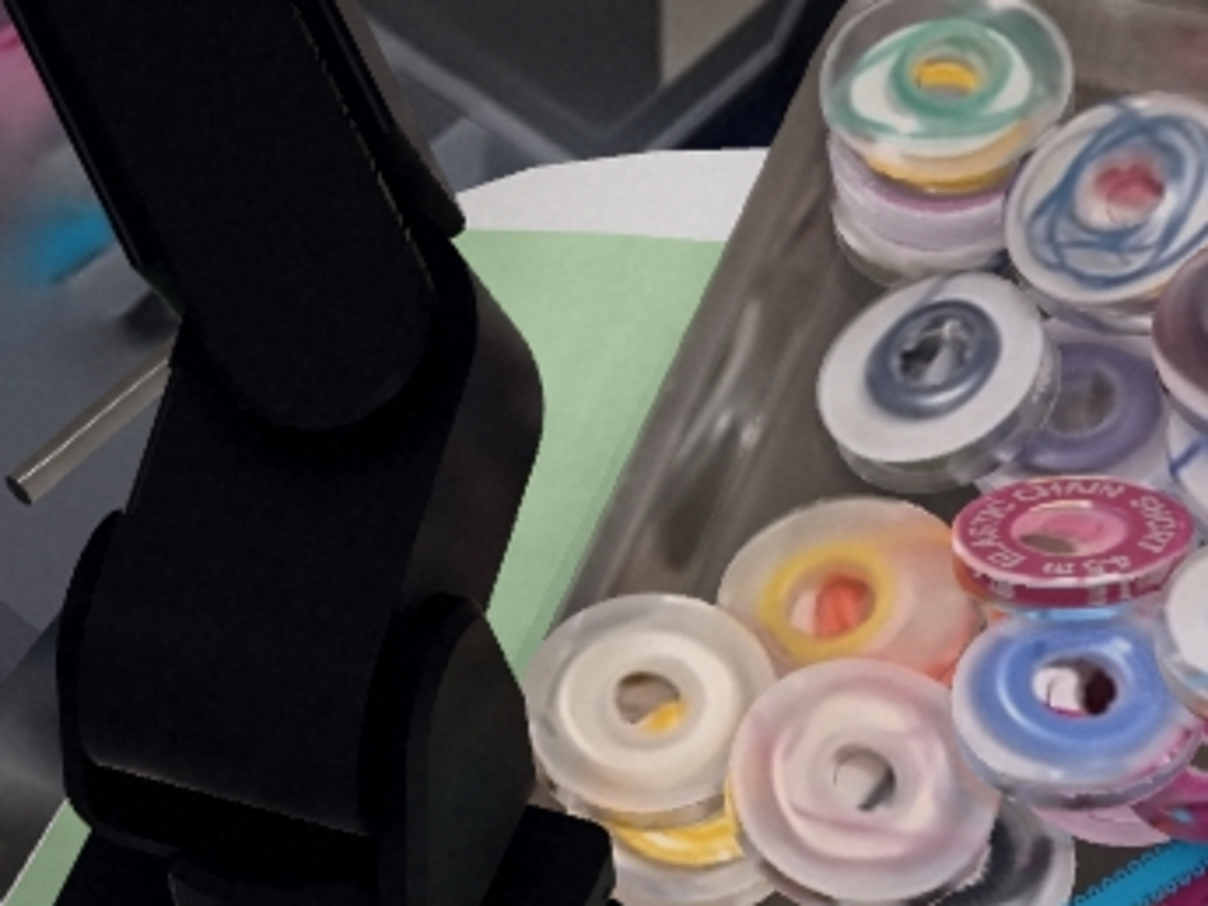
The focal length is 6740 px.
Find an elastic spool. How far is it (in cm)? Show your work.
Location: (1104, 746)
Opposite edges: (952, 716), (1186, 709)
Size in pixels = √((1186 - 952)² + (716 - 709)²) = 234 px
Real size ≈ 5.1 cm
Depth = focal length × real size / size in pixels = 6740 × 5.1 / 234 = 146.9 cm
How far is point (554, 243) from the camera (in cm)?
161.8
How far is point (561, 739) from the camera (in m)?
1.49
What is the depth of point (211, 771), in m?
1.26
